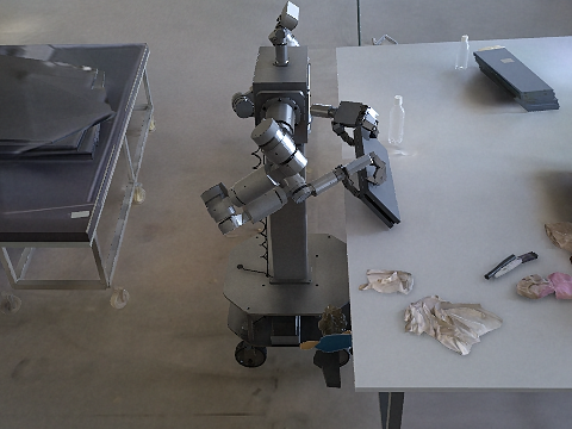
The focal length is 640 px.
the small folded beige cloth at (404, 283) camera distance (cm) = 200
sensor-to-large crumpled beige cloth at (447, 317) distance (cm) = 185
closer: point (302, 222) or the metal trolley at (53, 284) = point (302, 222)
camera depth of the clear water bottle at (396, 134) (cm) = 268
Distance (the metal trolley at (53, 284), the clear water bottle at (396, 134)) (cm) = 175
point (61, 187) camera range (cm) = 307
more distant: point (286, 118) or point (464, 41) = point (464, 41)
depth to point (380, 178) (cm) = 219
